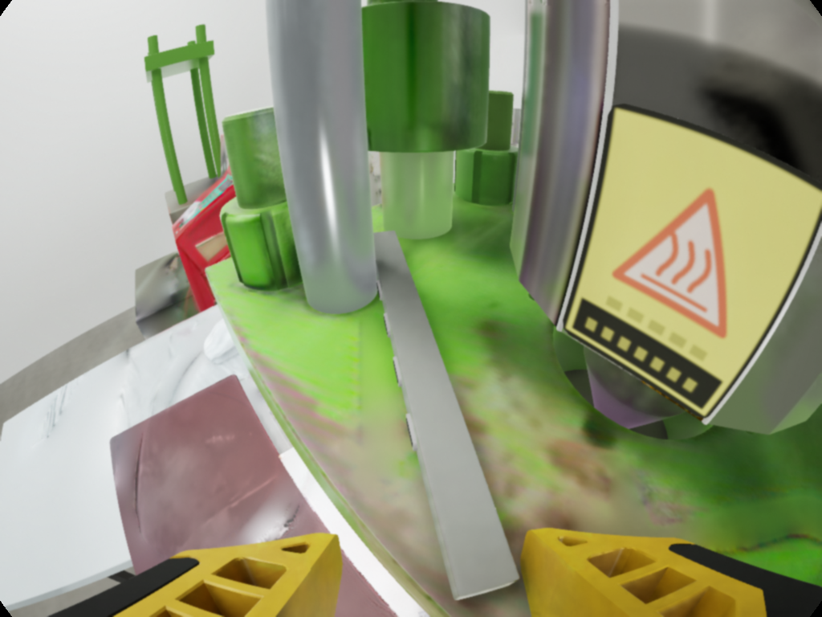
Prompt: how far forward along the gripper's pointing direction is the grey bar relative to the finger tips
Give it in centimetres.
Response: 1.8 cm

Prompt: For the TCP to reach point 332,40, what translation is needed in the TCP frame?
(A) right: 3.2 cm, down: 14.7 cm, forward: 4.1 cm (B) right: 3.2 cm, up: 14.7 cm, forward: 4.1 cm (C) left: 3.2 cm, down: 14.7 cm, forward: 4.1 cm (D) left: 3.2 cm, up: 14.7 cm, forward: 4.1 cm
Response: D

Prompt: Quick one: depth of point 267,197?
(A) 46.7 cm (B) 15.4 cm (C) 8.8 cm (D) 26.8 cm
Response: B

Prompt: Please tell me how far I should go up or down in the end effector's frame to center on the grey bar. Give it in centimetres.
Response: Up: 1.4 cm

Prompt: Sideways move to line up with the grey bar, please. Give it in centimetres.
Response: Right: 0.4 cm

